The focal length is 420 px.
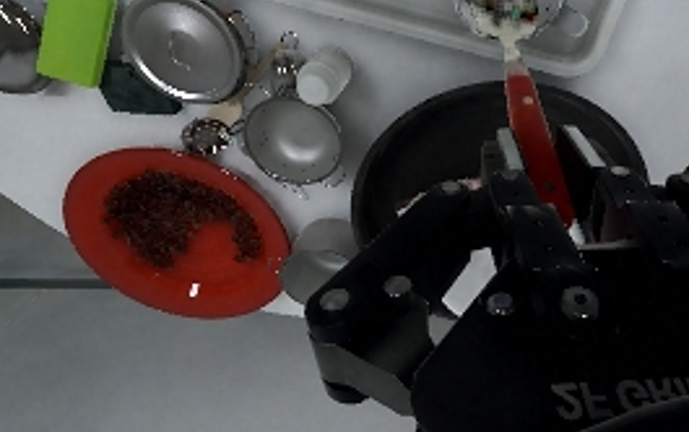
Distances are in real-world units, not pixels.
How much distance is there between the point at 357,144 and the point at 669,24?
336 millimetres

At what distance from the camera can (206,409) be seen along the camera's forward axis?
0.709m

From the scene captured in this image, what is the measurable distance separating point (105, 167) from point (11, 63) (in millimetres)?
120

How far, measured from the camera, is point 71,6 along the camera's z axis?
0.419 metres

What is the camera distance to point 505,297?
0.274 ft

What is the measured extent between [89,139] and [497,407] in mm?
567

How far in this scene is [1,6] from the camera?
0.437m

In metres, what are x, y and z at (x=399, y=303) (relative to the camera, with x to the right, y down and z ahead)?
(0.013, 0.017, 0.090)

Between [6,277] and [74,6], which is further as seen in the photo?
[6,277]

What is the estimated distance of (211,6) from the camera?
0.379 metres

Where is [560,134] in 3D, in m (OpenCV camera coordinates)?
(0.083, -0.031, 0.142)

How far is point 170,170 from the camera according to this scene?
525mm

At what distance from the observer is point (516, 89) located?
0.170m

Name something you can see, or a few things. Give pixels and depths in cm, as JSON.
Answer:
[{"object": "perforated metal bowl", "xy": [310, 131], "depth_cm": 46.3}, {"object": "red handled utensil", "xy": [513, 22], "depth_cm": 21.9}, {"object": "red plate", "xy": [211, 264], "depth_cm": 62.2}]

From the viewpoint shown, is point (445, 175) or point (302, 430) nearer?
point (445, 175)

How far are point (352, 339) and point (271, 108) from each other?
39.0 centimetres

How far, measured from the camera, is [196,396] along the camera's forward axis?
0.730 m
